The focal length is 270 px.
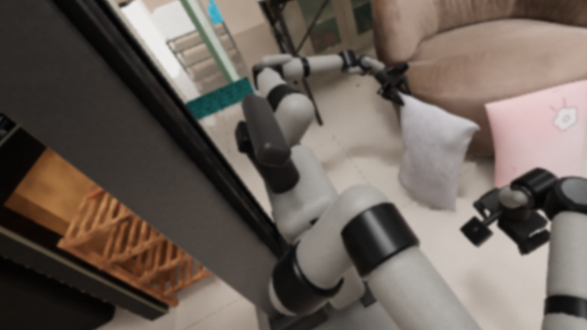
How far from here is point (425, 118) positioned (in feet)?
2.690

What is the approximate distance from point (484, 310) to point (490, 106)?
61.7cm

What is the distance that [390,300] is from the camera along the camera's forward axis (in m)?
0.293

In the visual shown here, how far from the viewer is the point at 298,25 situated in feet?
6.478

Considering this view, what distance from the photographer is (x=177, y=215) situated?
1.400 ft

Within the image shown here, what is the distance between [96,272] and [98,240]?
12.8 centimetres

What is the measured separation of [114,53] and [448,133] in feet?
2.598

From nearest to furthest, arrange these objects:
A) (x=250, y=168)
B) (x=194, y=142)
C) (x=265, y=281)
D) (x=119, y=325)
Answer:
(x=194, y=142), (x=265, y=281), (x=119, y=325), (x=250, y=168)

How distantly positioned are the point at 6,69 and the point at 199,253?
0.321 m

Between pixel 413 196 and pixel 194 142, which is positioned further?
pixel 413 196

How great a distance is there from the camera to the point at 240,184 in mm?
522

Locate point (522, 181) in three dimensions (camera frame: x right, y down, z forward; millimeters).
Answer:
(374, 28, 385)

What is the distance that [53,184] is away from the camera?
101.4cm

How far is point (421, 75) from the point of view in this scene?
954 millimetres

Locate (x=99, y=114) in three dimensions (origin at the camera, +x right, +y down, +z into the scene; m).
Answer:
(-0.193, -0.055, 0.319)

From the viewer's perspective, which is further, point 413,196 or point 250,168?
point 250,168

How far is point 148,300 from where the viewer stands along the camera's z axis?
3.648 feet

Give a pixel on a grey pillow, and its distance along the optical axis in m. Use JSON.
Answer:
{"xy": [437, 160], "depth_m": 0.823}
